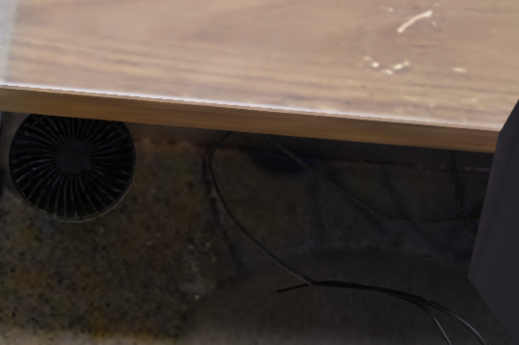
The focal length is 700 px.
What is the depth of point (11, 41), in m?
0.309
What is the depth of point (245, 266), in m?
1.182
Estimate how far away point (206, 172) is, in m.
1.236
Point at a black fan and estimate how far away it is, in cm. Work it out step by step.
Position in the image: (69, 148)
Endpoints: (8, 164), (133, 175)
Apparent size = sqrt((133 - 8)^2 + (175 - 164)^2) = 125 px
Actual size ≈ 20.4 cm
Distance = focal length * actual size / apparent size = 700 * 20.4 / 125 = 114.2 cm
